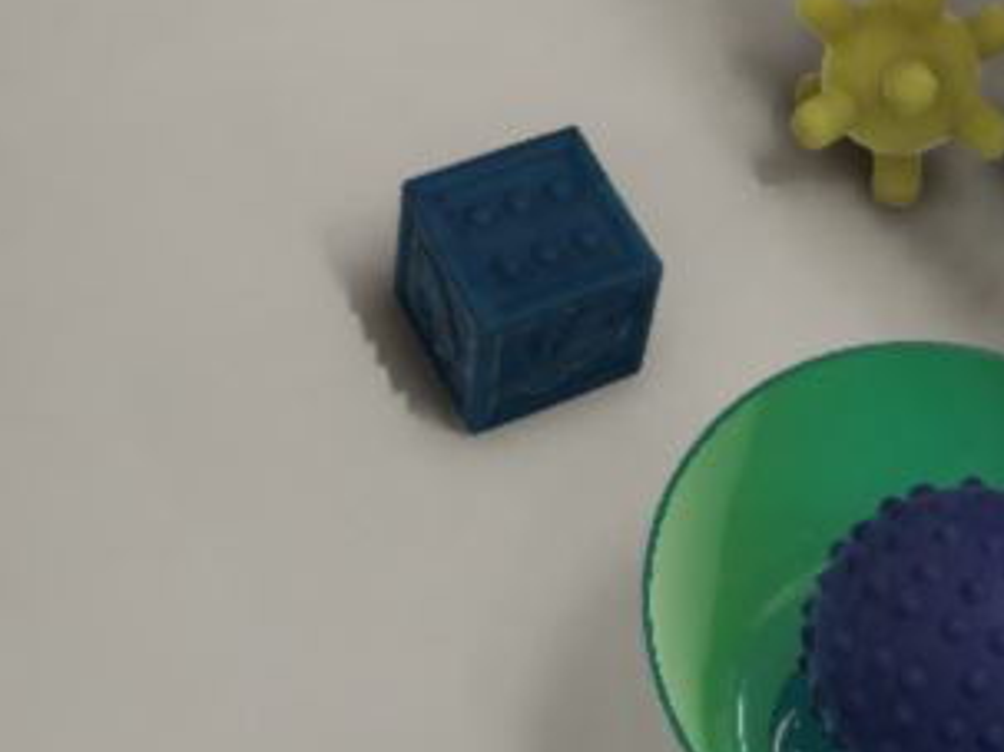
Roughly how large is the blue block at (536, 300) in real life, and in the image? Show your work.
Physical size ≈ 7.5 cm
Opposite edges: (478, 155), (575, 397)
Size in the image = sqrt((575 - 478)^2 + (397 - 155)^2) = 261 px
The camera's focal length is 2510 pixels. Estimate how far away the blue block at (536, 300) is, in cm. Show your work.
Depth = focal length * physical size / size in the image = 2510 * 7.5 / 261 = 72.1 cm
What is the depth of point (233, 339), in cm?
71.1
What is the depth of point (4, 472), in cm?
67.4
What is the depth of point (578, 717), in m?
0.659
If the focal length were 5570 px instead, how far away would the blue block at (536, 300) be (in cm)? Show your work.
Depth = focal length * physical size / size in the image = 5570 * 7.5 / 261 = 160.1 cm
